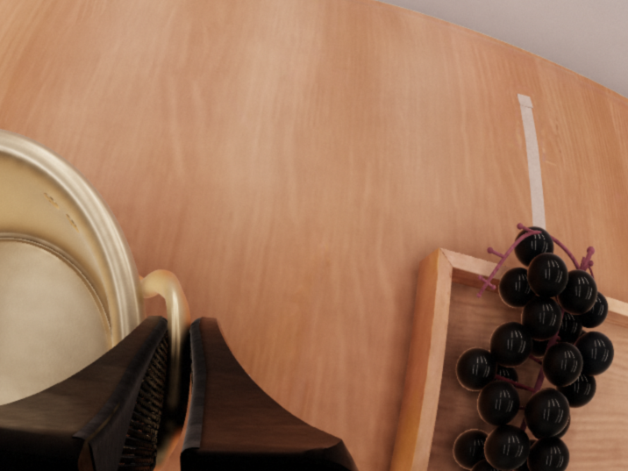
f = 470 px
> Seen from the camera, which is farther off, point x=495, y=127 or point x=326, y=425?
point x=495, y=127
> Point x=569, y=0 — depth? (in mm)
305
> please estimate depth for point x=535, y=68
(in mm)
358
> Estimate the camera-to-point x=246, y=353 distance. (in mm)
229
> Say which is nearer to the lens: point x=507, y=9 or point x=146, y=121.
point x=146, y=121
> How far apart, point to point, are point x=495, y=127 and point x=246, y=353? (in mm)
232
